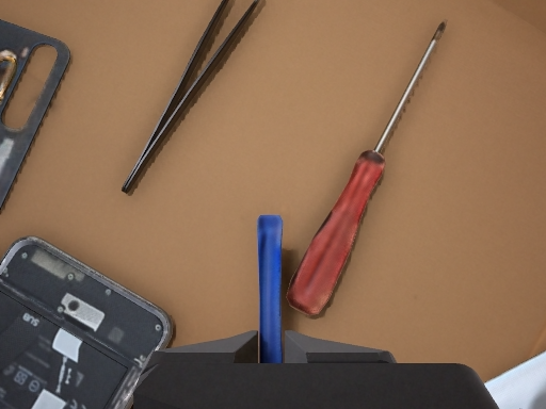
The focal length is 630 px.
Question: Compare the depth of the dark metal tweezers at pixel <139, 167> and pixel <328, 386>. Which is farther?
Answer: dark metal tweezers at pixel <139, 167>

Question: Compare the depth of the red handled screwdriver at pixel <339, 225> and pixel <396, 379>. Which is farther?
Answer: red handled screwdriver at pixel <339, 225>

Question: Compare the depth of pixel <87, 290> and pixel <157, 394>. Which is farther?
Answer: pixel <87, 290>

Question: Compare the depth of pixel <76, 307> and pixel <346, 364>. Which is farther?
Answer: pixel <76, 307>

Question: Need depth of pixel <96, 316> from the camera. Use meters. Just the number.
Answer: 0.250

